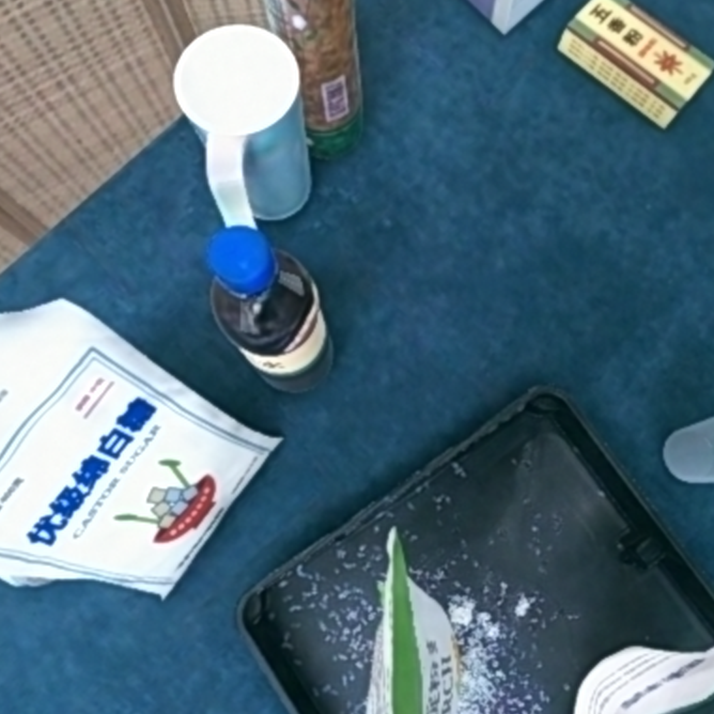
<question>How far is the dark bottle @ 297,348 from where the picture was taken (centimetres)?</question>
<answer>roughly 29.1 cm</answer>
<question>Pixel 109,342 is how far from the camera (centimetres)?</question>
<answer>roughly 24.7 cm</answer>
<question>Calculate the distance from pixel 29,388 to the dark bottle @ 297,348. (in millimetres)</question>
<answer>roughly 134 mm</answer>
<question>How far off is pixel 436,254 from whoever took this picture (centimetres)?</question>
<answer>roughly 40.7 cm</answer>
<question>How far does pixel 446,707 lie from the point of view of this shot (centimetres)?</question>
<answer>roughly 16.9 cm</answer>
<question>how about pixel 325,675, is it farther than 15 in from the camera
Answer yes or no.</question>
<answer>no</answer>
